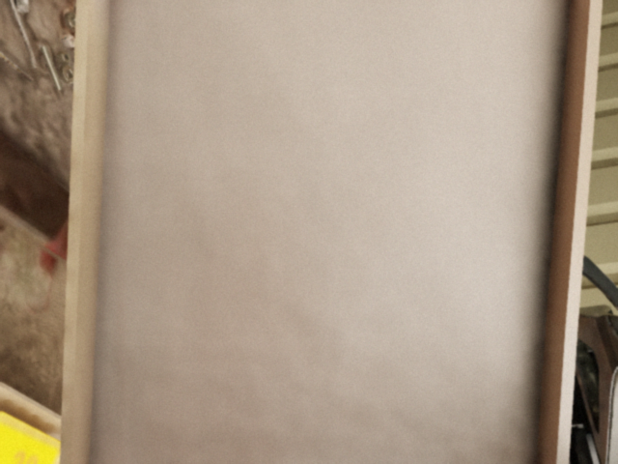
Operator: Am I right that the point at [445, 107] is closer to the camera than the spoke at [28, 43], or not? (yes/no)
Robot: Yes.
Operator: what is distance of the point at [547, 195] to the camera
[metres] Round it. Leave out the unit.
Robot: 0.09
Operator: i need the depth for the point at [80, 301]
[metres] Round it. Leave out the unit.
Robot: 0.09
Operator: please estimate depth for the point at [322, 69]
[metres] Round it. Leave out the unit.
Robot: 0.09
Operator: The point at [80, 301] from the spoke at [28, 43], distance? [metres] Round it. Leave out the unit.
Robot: 0.29
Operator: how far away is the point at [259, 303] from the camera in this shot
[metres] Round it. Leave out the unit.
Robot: 0.09
